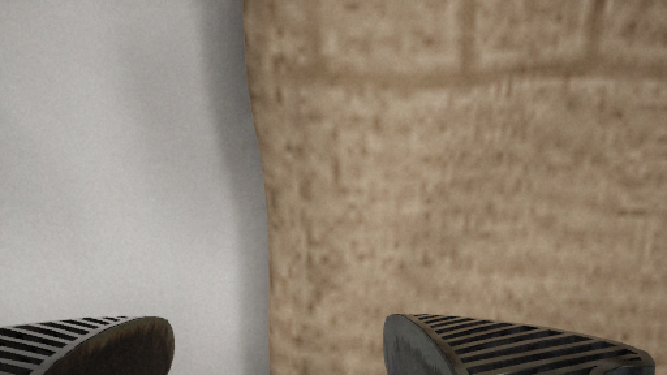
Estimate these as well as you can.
Input: In camera terms, does the TCP go up or down to point at the spot at (197,194)?
Output: It has to go up to point at the spot at (197,194).
Input: Looking down the gripper's axis, how far ahead of the tips is the spot at (581,225)?
Output: Roughly 13 mm.
Input: Sighting down the gripper, is the spot at (581,225) within 44 mm of that line? Answer yes or no.
Output: no
Input: How far is the spot at (197,194) laterally from where the fingertips are?
Output: That's 18 mm to the left.
